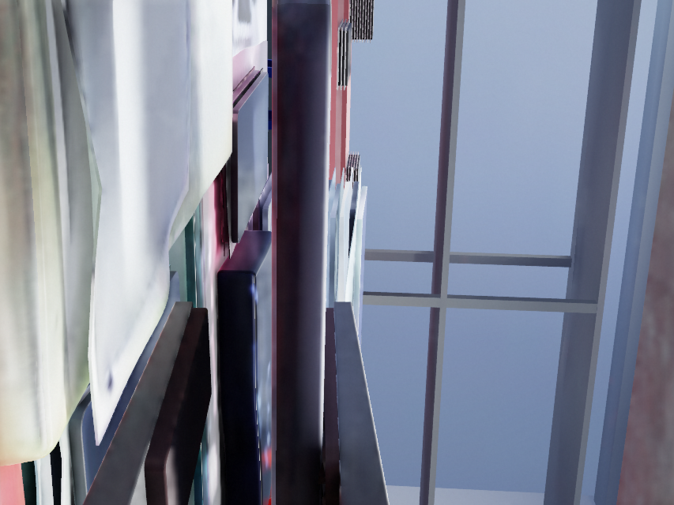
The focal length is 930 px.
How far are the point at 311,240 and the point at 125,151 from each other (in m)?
0.310

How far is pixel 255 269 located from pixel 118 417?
419mm

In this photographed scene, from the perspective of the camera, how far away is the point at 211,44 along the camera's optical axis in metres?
0.748

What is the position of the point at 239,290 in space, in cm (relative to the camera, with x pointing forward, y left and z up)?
(94.2, 9.8, -3.9)

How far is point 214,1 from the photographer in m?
0.753

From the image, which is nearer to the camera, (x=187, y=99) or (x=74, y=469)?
(x=74, y=469)

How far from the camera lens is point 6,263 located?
312mm

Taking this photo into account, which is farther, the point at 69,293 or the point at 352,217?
the point at 352,217

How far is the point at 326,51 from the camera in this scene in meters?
0.115

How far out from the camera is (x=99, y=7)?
1.188ft

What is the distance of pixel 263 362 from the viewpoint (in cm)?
101.6

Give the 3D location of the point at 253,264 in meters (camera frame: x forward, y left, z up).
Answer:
(0.961, 0.086, -0.013)

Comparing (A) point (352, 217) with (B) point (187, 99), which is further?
(A) point (352, 217)

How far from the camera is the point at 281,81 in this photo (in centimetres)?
11.6

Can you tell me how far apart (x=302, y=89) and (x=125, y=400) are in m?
0.470

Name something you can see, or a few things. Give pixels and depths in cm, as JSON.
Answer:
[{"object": "dark tablet", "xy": [302, 255], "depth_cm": 12.4}, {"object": "pale grey sheet", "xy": [119, 46], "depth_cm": 39.8}]

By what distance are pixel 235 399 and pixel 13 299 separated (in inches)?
26.66

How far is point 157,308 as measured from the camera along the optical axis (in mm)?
469
